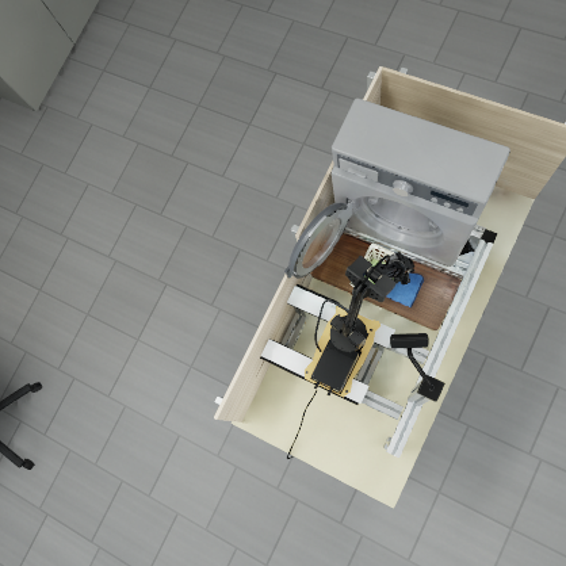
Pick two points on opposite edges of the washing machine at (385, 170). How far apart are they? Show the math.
Physical size ≈ 36.4 cm
Edges: (332, 150), (483, 209)
Size in pixels = √((483 − 332)² + (209 − 150)²) = 162 px
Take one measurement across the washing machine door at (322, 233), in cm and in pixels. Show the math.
Physical size ≈ 22.9 cm
Edges: (293, 277), (343, 203)
Size in pixels = √((343 − 293)² + (277 − 203)²) = 89 px
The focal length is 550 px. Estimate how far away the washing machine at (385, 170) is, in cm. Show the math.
Distance from the camera = focal length × physical size ÷ size in pixels = 550 × 36.4 ÷ 162 = 123.6 cm
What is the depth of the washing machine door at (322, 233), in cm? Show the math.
Distance from the camera = focal length × physical size ÷ size in pixels = 550 × 22.9 ÷ 89 = 141.5 cm
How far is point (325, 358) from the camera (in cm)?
151.5
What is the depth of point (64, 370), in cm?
271.1
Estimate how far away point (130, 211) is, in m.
2.814
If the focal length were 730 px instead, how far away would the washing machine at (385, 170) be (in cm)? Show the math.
Distance from the camera = focal length × physical size ÷ size in pixels = 730 × 36.4 ÷ 162 = 164.0 cm
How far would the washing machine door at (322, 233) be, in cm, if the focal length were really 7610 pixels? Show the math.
Distance from the camera = focal length × physical size ÷ size in pixels = 7610 × 22.9 ÷ 89 = 1958.1 cm
